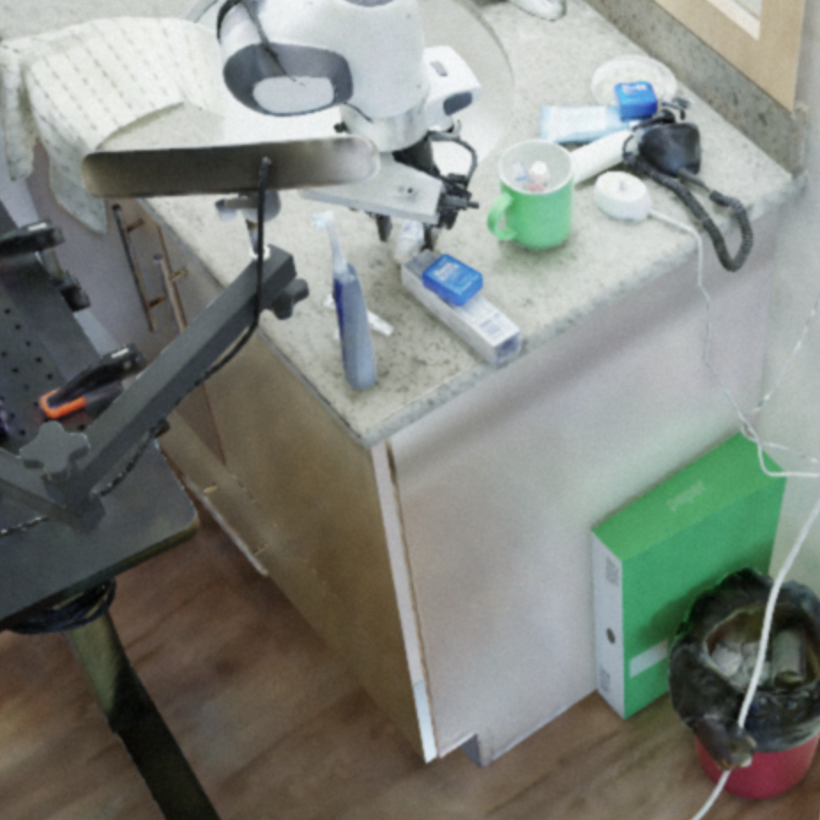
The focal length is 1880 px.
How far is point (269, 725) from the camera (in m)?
2.587
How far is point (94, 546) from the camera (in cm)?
177.6
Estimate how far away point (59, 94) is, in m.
2.045
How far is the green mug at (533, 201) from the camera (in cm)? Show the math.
Actual span ~ 10.8 cm
Endpoints: (524, 247), (546, 141)
Span in pixels = sqrt((546 - 524)**2 + (247 - 141)**2) = 108 px
Depth = focal length * actual span / span in pixels = 1880 * 10.8 / 108 = 188.0 cm
